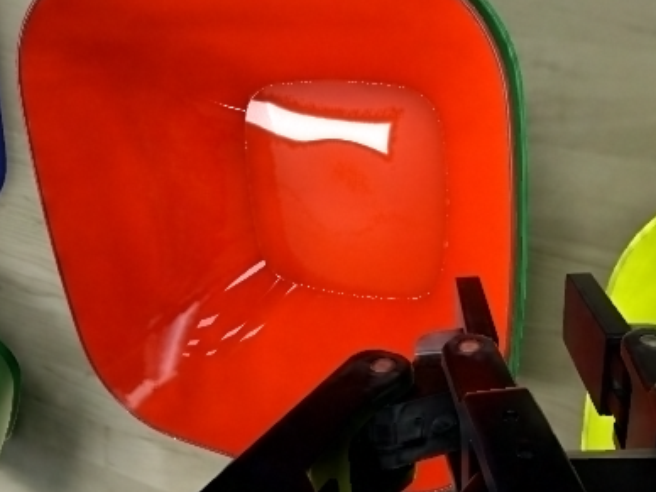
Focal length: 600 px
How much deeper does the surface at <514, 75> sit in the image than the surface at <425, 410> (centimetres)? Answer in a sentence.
That's about 5.0 cm.
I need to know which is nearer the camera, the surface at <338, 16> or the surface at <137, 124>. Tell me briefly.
Going with the surface at <338, 16>.
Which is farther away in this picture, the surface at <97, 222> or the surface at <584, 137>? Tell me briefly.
Looks like the surface at <97, 222>.
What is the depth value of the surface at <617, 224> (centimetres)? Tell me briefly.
24.5 cm from the camera.
